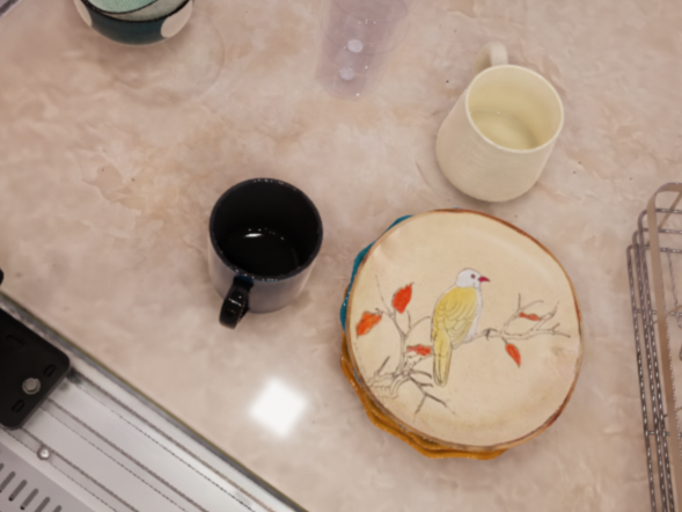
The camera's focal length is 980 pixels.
less depth (the cream plate at (445, 313) vs the cream mug at (517, 109)): The cream plate.
less depth (the dark green spotted bowl at (139, 33) vs point (482, 20)): The dark green spotted bowl at (139, 33).
distant one of point (352, 418), point (617, 83): Point (617, 83).
point (486, 485) depth value: 79.9 cm.
point (354, 297) camera depth: 76.6 cm.
camera range to the clear drinking glass at (360, 79): 88.6 cm.
the dark blue mug at (271, 224) distance to camera: 84.4 cm.
point (344, 320) depth estimate: 76.8 cm.
